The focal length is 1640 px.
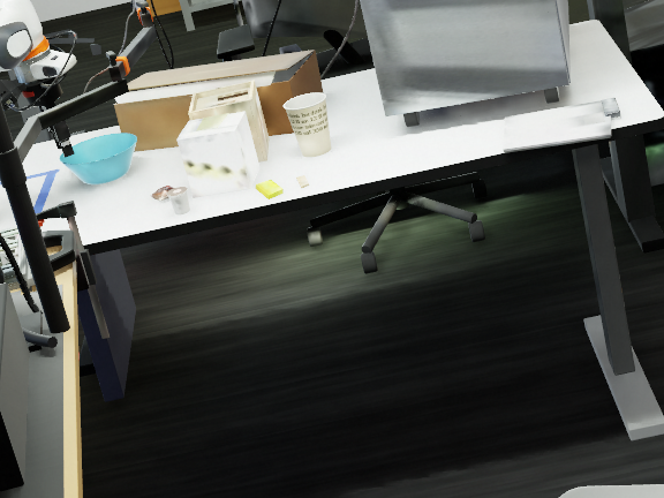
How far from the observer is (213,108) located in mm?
3451

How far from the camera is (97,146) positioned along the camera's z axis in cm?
369.2

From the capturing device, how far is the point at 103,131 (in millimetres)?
3953

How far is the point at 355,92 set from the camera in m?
3.80

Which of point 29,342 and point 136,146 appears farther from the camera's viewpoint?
point 136,146

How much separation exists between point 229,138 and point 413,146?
0.38m

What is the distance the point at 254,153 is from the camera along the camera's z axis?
3.43 meters

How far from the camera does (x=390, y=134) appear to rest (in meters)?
3.48

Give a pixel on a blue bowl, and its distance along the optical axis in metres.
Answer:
(93, 170), 3.555 metres

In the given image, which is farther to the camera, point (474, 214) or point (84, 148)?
point (474, 214)

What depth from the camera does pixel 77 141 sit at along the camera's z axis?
12.893 ft

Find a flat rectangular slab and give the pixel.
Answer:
(563,130)

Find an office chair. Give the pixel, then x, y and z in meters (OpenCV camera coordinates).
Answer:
[402, 197], at (0.212, -0.153, 4.898)

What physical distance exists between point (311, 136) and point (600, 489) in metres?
1.24

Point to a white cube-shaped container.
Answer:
(212,158)

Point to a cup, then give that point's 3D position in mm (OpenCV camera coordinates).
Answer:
(300,111), at (-66, -286, 3400)

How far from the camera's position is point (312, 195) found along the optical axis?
325.1 centimetres

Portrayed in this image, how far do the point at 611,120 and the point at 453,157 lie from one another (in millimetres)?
323

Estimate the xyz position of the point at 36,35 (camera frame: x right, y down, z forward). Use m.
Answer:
(-0.600, -0.434, 3.337)

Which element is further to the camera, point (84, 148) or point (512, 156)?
point (84, 148)

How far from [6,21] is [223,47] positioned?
1338mm

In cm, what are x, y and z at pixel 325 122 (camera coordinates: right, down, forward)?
(-1.3, -26.4, 343.4)
